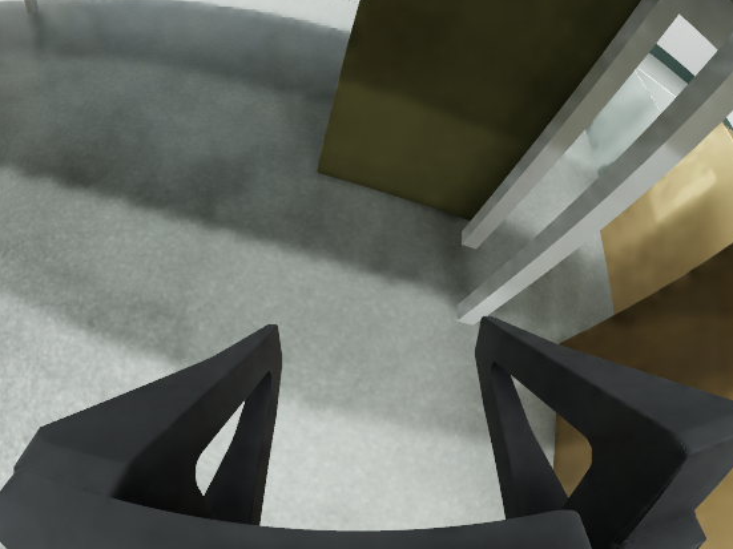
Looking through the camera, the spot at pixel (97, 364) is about 582 millimeters away.
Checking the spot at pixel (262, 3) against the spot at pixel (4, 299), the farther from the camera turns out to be the spot at pixel (262, 3).
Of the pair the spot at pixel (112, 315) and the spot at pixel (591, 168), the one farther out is the spot at pixel (591, 168).
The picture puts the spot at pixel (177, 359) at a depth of 633 millimeters.
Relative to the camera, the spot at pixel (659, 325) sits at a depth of 559 millimeters.
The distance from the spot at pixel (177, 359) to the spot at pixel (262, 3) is 1363 millimeters.
